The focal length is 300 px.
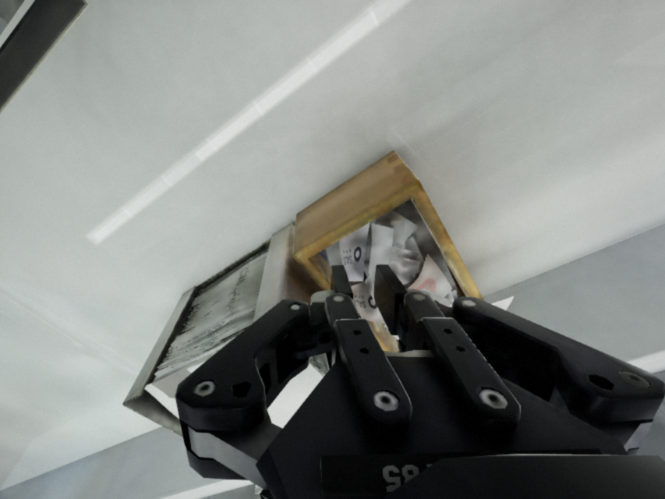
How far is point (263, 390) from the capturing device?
78 millimetres

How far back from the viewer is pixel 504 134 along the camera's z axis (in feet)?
0.731

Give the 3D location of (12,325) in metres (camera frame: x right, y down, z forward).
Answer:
(-0.349, 0.083, 0.298)

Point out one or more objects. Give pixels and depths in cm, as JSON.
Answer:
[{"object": "small packet", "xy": [384, 246], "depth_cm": 20.2}, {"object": "pink packet", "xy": [427, 279], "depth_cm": 22.0}, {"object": "salt packet", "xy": [352, 267], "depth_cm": 20.2}]

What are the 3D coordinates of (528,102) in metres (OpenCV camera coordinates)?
(0.129, -0.098, 0.212)

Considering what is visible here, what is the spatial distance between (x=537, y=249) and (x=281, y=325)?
267 mm

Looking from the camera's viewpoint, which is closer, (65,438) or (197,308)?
(197,308)

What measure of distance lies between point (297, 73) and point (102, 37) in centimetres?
11.9

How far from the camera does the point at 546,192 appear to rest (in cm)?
25.1

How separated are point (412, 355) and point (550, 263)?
0.260 m

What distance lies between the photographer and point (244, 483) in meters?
0.307

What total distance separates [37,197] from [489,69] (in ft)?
1.127

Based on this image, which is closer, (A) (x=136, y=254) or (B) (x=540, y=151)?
(B) (x=540, y=151)

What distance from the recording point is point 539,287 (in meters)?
0.290

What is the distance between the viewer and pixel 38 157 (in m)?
0.205

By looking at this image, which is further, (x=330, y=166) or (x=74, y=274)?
(x=74, y=274)

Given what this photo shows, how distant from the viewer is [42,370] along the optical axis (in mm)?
344

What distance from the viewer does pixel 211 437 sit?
0.245 feet
